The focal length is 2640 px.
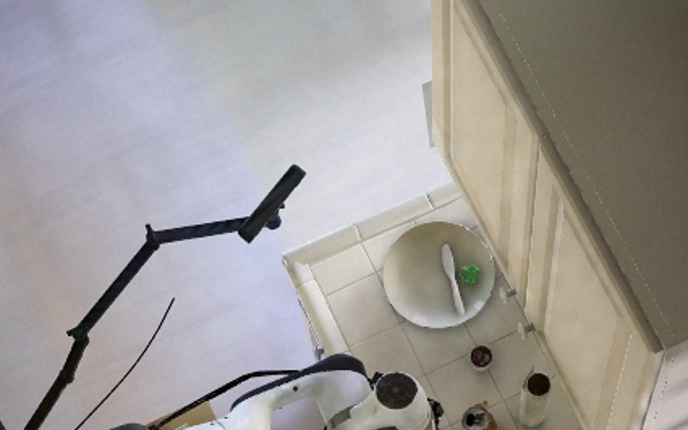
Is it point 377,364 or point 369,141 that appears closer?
point 377,364

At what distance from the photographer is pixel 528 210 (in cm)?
406.4

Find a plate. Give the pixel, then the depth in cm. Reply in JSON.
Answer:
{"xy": [403, 264], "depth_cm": 509.3}

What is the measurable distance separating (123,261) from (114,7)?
0.633 meters

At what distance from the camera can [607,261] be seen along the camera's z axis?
12.022 ft

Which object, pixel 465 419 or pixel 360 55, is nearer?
pixel 465 419

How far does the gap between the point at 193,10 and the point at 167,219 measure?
20.56 inches

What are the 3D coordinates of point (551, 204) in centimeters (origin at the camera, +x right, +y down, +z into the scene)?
(30.2, -1.5, 384.5)

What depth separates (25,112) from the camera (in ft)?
20.442

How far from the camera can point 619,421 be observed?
4.115m

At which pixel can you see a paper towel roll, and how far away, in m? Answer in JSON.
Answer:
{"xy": [541, 385], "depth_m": 4.844}

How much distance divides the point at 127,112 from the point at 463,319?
1.462m

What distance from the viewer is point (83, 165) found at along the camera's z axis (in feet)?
20.290

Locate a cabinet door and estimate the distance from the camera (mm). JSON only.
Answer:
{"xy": [572, 304], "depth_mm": 4054}

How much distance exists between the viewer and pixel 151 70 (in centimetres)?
624.9

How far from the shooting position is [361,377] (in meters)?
4.561

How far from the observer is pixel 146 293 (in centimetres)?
608.4

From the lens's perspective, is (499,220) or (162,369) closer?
(499,220)

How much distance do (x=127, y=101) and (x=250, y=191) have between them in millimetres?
371

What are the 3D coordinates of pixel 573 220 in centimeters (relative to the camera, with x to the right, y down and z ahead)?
(32.5, 0.8, 372.8)
